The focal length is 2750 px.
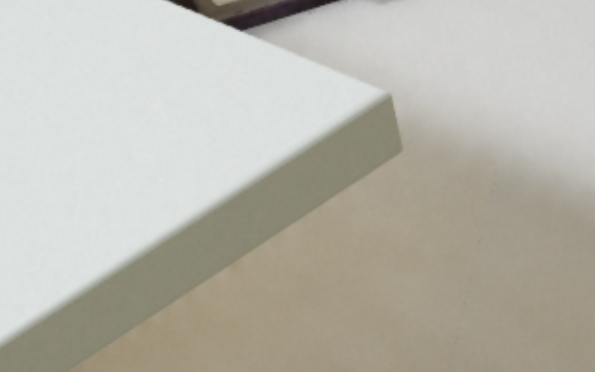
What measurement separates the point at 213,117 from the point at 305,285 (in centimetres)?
33.9

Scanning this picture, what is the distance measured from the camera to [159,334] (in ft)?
3.119

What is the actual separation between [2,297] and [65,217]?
30mm

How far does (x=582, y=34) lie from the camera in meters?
1.064

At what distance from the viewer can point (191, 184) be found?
601 mm

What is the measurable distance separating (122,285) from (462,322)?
0.351 meters

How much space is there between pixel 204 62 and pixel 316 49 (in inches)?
17.77

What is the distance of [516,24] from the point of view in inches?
42.52

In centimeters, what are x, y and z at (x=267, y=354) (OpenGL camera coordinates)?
(-1.0, -5.7, -92.8)

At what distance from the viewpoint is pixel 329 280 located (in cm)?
95.8

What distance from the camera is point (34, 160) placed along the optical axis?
62.4cm

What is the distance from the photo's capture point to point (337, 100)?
61.9 centimetres

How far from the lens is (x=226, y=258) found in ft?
1.972

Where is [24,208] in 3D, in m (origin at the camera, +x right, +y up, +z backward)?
(-0.060, -0.005, -0.607)

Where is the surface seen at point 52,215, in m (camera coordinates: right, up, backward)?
(-0.054, -0.006, -0.602)

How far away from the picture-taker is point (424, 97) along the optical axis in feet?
3.439
